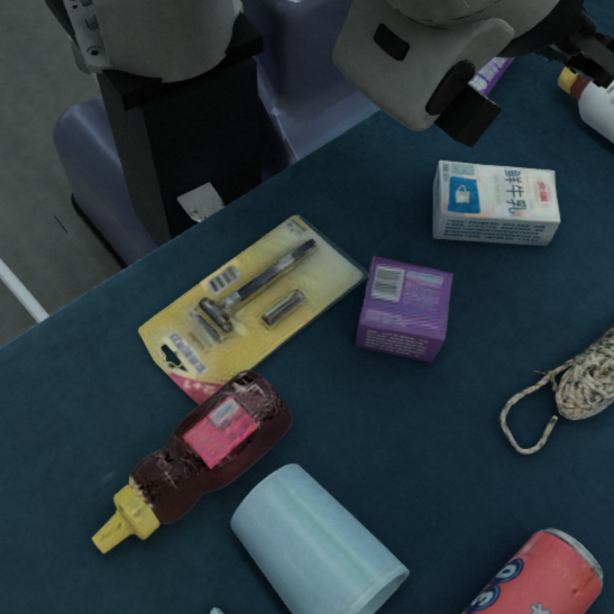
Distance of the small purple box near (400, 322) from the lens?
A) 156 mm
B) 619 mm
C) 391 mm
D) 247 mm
B)
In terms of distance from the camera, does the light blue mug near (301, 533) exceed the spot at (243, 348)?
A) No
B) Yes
A)
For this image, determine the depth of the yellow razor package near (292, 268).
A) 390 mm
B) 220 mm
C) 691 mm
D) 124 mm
C)
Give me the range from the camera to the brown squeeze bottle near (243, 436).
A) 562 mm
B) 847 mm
A)
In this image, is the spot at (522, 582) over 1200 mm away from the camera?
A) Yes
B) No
B)
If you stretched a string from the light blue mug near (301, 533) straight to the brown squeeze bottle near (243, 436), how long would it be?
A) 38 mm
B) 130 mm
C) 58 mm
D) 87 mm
D)
